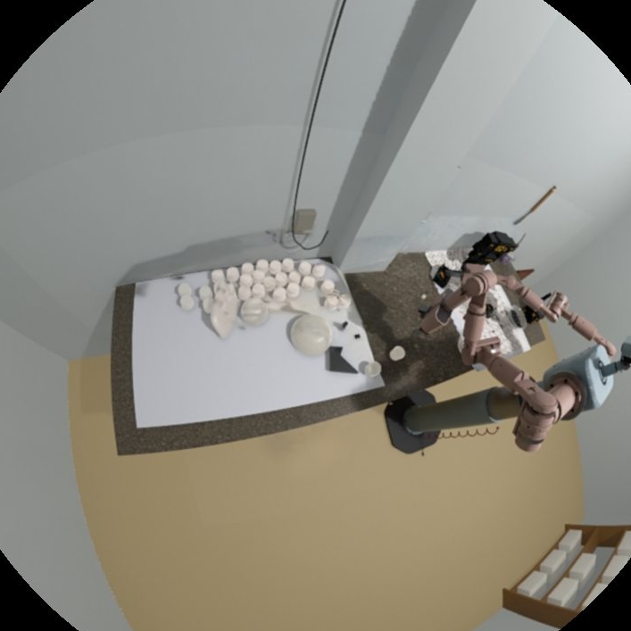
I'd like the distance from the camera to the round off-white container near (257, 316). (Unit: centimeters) 94.7 centimetres from the camera.
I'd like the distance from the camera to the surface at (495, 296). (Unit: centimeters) 135.4 centimetres from the camera.
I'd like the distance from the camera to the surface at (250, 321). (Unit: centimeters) 96.1 centimetres from the camera.
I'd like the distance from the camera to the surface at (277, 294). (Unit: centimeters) 101.7 centimetres from the camera.
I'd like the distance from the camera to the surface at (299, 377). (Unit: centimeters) 93.7 centimetres from the camera.
